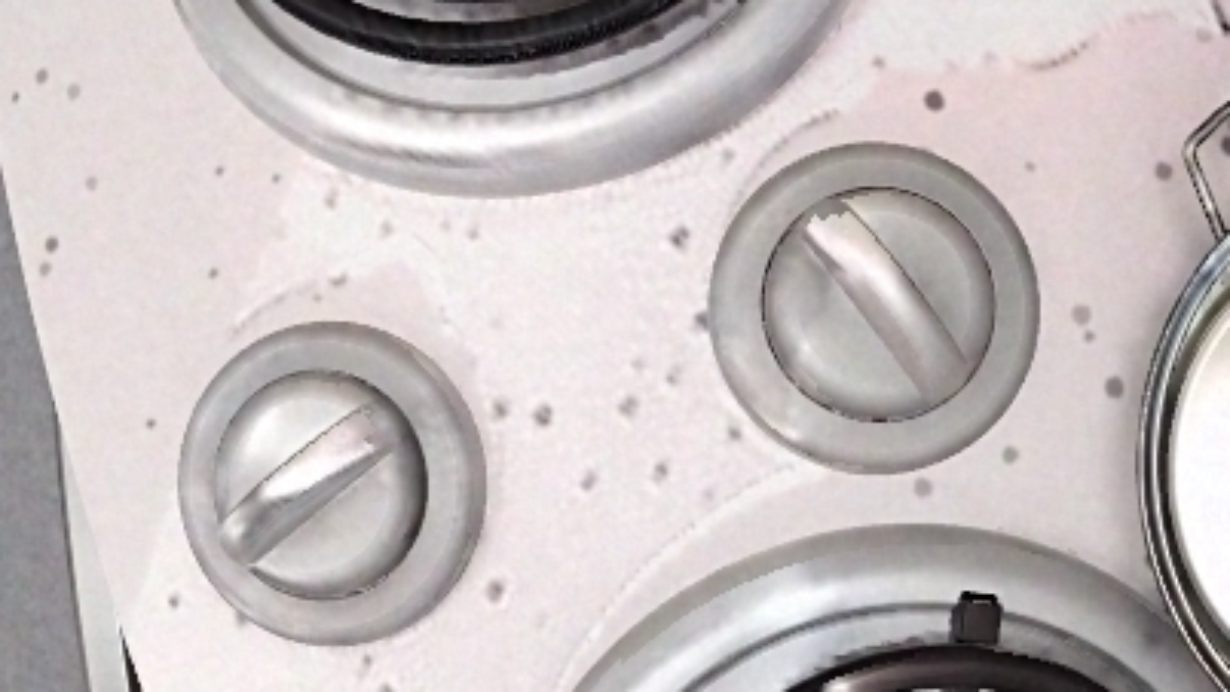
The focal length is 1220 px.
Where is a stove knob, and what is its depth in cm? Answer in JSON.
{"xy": [279, 500], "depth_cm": 17.7}
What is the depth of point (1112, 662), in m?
0.19
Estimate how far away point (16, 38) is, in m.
0.20
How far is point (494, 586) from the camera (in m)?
0.20
